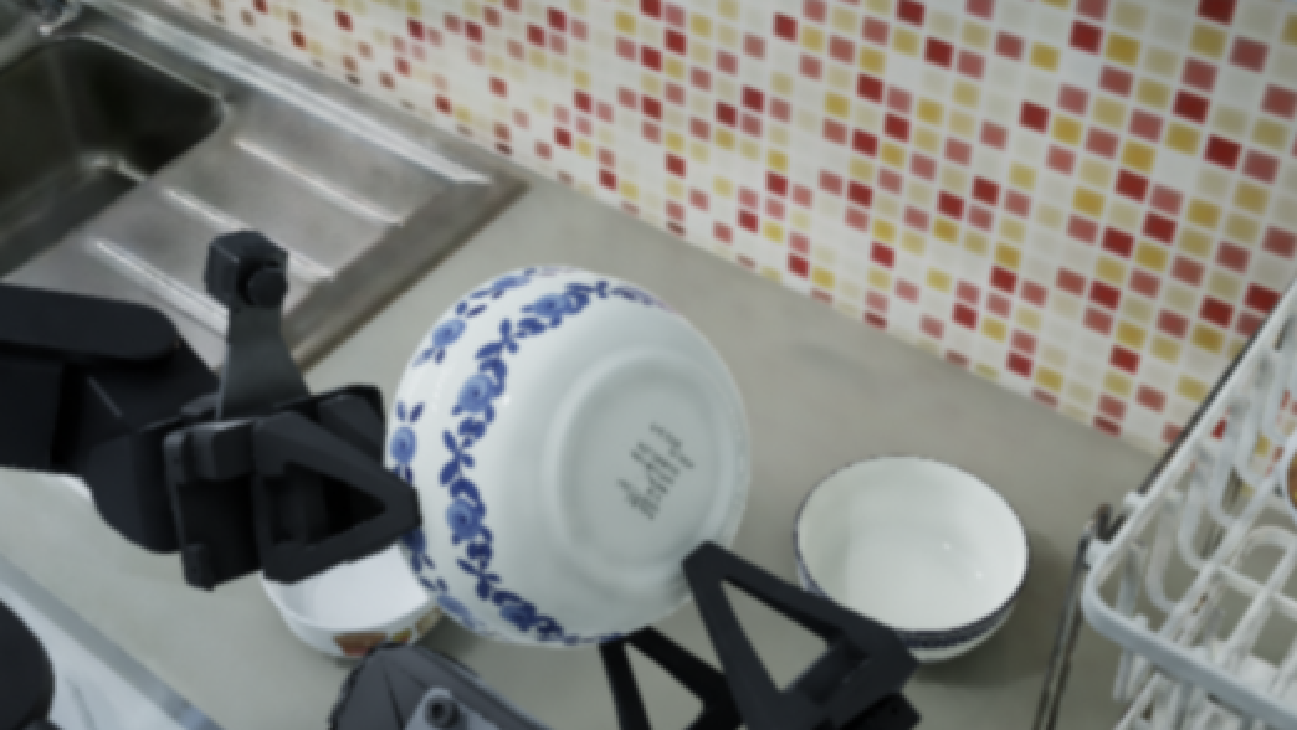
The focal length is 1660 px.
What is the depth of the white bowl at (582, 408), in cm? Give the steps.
True size ≈ 14.4 cm
Edge pixels: (547, 645), (587, 270)
Size in pixels = √((587 - 547)² + (645 - 270)²) = 377 px
Distance from the camera = focal length × true size / size in pixels = 1660 × 14.4 / 377 = 63.4 cm
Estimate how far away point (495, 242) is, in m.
1.484
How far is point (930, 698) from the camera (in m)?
1.103
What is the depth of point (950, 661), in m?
1.122
